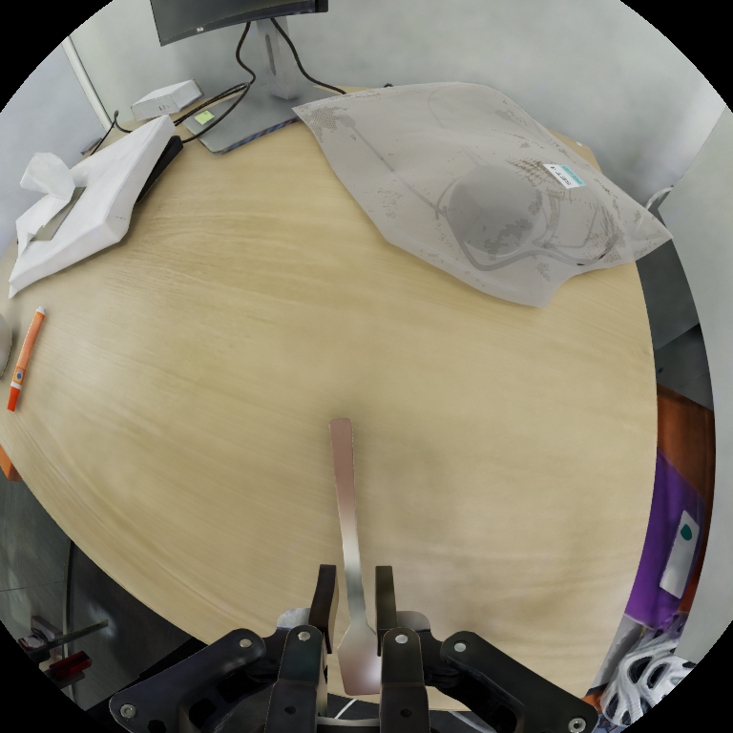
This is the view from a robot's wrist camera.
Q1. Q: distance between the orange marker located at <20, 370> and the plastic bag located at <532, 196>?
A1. 56.2 centimetres

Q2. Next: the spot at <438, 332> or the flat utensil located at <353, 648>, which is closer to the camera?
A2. The flat utensil located at <353, 648>

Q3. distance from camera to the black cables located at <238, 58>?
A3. 24.9 centimetres

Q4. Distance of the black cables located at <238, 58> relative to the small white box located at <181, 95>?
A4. 27.5 centimetres

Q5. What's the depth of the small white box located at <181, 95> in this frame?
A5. 37.8 centimetres

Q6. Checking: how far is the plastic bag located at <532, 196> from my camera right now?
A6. 20.6 centimetres

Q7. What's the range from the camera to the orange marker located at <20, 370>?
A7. 19.1 centimetres

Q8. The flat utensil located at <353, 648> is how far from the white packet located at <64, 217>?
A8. 55.0 centimetres

